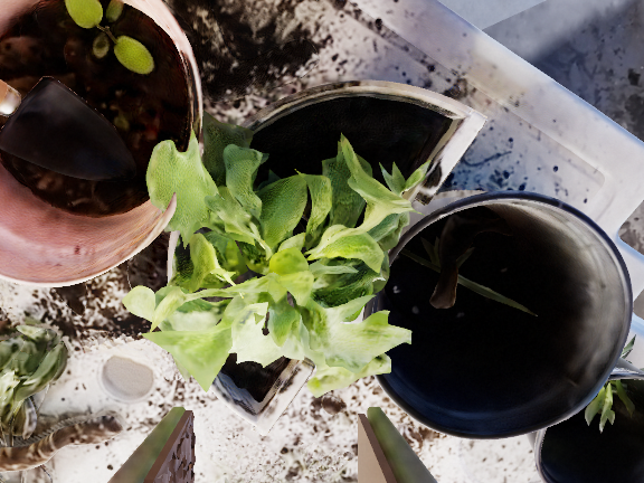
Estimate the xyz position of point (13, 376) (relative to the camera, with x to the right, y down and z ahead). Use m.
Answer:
(-0.235, 0.103, 0.421)

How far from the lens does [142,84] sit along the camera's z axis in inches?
12.26

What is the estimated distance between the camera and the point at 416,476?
11.1 centimetres

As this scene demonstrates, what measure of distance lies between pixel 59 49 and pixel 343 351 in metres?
0.219

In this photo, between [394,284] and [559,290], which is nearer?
[559,290]

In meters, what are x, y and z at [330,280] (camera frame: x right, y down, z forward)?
(0.004, 0.020, 0.291)

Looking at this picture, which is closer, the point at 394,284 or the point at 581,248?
the point at 581,248

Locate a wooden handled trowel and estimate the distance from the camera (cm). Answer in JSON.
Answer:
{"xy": [51, 140], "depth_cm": 29.5}

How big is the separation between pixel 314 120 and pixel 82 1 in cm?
13.2

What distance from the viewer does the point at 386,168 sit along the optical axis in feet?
0.990

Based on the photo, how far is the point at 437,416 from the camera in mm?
338

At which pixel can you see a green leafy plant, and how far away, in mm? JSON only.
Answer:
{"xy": [318, 284], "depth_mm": 289}

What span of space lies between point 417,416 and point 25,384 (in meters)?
0.281

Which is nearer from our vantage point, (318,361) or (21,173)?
(318,361)

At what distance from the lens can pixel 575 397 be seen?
33.1 centimetres

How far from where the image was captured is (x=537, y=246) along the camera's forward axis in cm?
37.9

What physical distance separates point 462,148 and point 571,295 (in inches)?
5.20

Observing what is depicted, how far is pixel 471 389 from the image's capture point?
364mm

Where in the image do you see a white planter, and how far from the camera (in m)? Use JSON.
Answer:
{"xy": [436, 139], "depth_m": 0.301}

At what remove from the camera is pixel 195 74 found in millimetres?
244
